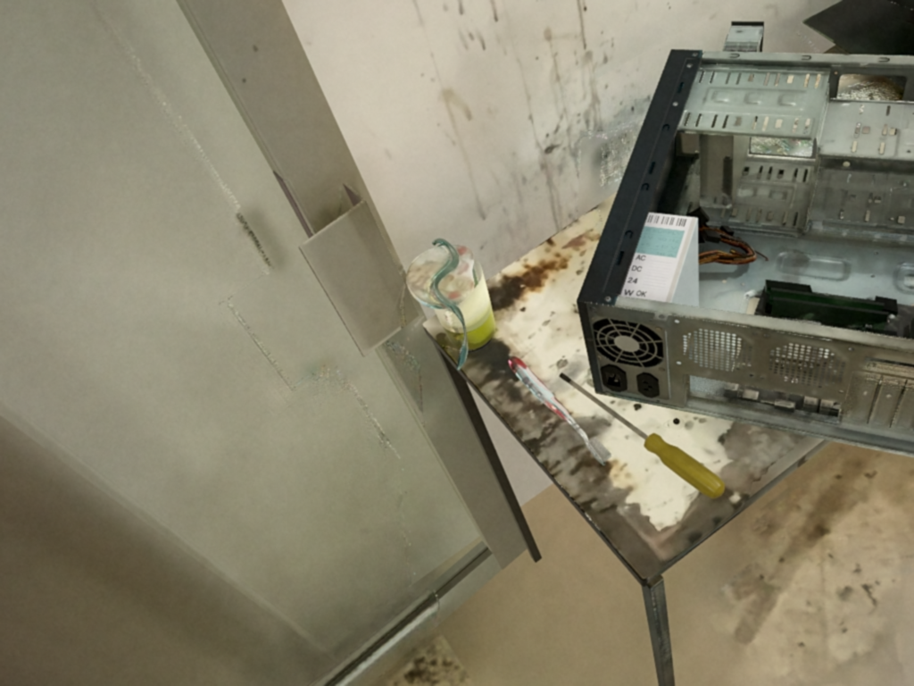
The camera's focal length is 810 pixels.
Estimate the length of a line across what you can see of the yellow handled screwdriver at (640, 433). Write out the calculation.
Actual span ≈ 22.4 cm
Opposite edges: (559, 375), (722, 493)
Span in the image = √((722 − 559)² + (493 − 375)²) = 201 px
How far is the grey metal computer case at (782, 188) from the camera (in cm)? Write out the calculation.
Actual span ≈ 42.4 cm
Opposite edges: (736, 421), (810, 53)
Span in the image = √((810 − 736)² + (421 − 53)²) = 375 px
Distance from the camera = focal length × actual span ÷ span in the image = 810 × 42.4 ÷ 375 = 91.6 cm
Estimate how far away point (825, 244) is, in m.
0.961
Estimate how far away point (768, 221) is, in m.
0.990
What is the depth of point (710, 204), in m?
1.020
